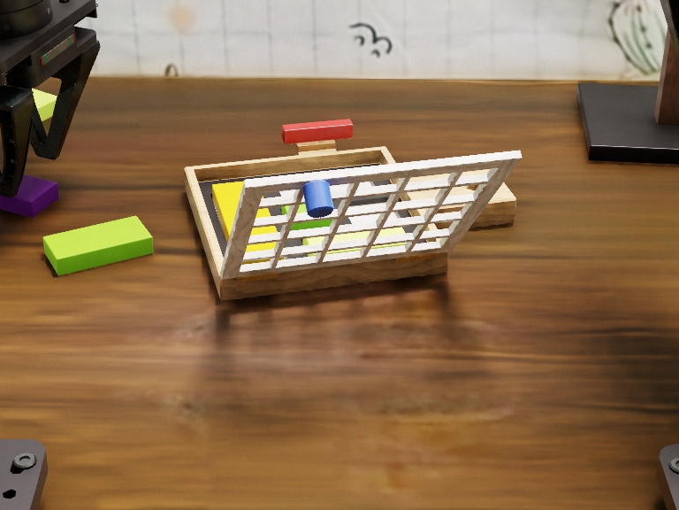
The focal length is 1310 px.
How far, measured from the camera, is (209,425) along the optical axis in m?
0.611

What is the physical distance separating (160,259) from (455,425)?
0.213 metres

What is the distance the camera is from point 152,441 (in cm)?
60.1

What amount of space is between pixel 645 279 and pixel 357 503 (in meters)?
0.245

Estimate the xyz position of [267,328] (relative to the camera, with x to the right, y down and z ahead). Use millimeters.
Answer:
(-38, 38, 680)

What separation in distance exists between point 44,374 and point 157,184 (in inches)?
7.93

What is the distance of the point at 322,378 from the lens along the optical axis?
2.112ft

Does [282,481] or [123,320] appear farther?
[123,320]

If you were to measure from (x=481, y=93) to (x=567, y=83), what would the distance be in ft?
0.219

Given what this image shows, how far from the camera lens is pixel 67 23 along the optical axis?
2.404 ft

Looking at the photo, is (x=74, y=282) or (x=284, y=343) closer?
(x=284, y=343)

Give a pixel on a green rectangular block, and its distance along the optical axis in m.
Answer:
[95, 245], 0.727 m

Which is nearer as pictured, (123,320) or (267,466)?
(267,466)

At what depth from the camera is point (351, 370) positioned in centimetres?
65.0

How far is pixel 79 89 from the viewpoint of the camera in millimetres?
773

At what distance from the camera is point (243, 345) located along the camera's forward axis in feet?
2.187

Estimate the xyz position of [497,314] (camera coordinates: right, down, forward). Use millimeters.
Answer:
(84, 32, 694)

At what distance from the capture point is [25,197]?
0.774 m
